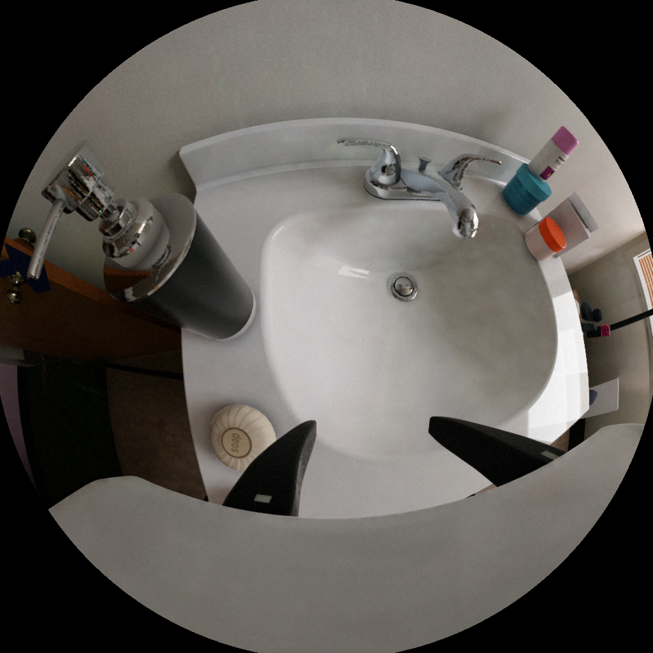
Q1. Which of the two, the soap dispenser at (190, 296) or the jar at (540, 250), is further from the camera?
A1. the jar

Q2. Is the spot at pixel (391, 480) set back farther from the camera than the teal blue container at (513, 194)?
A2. nope

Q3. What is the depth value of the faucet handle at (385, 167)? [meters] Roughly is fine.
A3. 0.21 m

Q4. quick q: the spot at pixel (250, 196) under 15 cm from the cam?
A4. nope

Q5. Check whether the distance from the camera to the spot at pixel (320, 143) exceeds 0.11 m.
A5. yep

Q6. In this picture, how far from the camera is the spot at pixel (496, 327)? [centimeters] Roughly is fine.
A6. 31 cm

